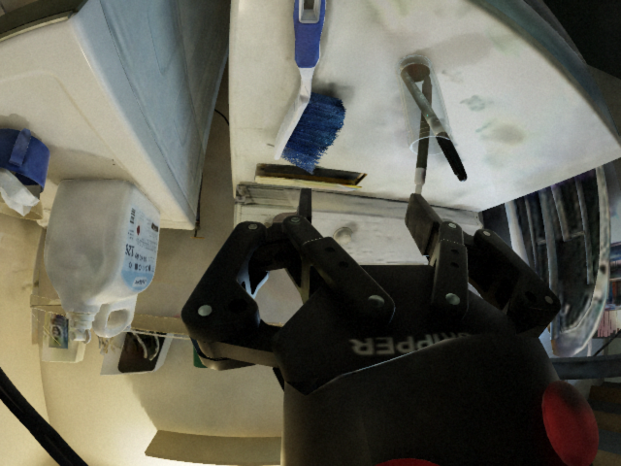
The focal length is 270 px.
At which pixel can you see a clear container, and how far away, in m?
[415,90], 0.221 m

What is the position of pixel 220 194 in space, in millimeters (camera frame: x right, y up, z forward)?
(-343, 146, 996)

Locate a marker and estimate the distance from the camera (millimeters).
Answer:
(459,171), 206 millimeters

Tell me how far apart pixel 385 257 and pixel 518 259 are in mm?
660

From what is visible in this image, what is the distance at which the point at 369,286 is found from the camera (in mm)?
79

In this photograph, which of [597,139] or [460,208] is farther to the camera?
[460,208]

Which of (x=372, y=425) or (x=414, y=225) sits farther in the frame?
(x=414, y=225)

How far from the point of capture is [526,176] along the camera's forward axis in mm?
477

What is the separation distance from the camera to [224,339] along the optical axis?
0.244 ft

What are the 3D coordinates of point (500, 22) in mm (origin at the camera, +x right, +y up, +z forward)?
(178, 197, 156)

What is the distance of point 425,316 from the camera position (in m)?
0.077

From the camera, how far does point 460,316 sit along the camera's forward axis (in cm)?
7.0

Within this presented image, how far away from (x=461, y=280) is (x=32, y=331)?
138.7 cm

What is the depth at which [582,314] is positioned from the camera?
0.565 meters

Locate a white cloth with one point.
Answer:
[16,193]

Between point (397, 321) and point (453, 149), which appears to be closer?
point (397, 321)

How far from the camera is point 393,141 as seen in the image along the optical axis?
1.357 feet

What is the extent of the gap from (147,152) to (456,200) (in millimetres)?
718

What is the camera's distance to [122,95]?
18.5 cm

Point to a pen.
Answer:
(423, 164)

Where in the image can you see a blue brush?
(311, 120)

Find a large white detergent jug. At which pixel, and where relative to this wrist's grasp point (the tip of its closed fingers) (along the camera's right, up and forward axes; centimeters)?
(96, 241), offset (-33.8, -3.2, 13.9)

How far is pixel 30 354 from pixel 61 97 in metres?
1.207
